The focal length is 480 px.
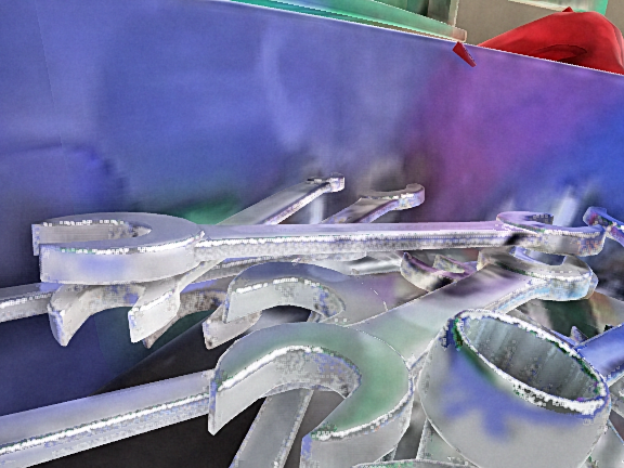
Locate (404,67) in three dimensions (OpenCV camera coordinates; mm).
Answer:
(40, -72, 206)

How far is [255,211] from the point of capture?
0.454 feet

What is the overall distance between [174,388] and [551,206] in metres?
0.180

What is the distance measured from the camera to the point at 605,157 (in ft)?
0.626

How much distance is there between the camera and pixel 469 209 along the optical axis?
0.218 meters

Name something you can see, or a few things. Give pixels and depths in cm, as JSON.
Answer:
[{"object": "wrench", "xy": [353, 366], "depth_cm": 6.6}]

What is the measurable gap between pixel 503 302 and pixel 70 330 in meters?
0.079

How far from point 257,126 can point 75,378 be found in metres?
0.086

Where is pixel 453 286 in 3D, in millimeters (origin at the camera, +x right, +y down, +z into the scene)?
(30, 11, 101)

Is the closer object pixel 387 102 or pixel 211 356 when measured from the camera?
pixel 211 356

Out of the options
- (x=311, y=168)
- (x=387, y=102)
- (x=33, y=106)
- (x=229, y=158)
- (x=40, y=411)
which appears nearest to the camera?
(x=40, y=411)

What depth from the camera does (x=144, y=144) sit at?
0.114 meters

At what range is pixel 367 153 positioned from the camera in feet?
0.693

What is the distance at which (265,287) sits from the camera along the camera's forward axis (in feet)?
0.340

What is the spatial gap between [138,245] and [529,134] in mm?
177

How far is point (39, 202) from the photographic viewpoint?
9.5 cm

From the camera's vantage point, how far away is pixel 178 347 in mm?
122

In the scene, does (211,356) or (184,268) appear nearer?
(184,268)
